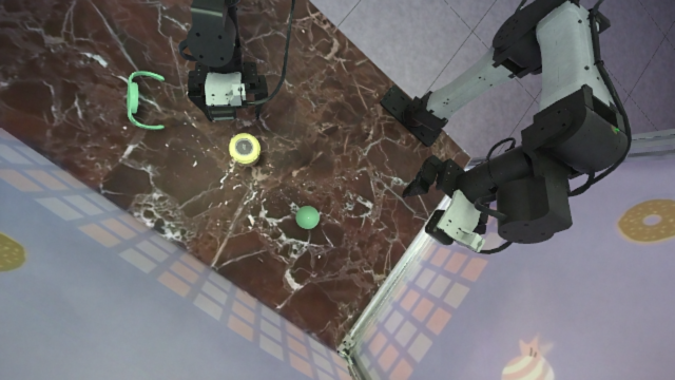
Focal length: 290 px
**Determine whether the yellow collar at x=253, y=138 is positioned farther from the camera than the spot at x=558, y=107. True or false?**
True.

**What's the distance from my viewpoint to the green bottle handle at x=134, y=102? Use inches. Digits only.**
24.7

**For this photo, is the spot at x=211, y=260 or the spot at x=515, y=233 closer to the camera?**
spot at x=515, y=233

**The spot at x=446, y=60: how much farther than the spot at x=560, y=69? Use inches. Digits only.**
53.7

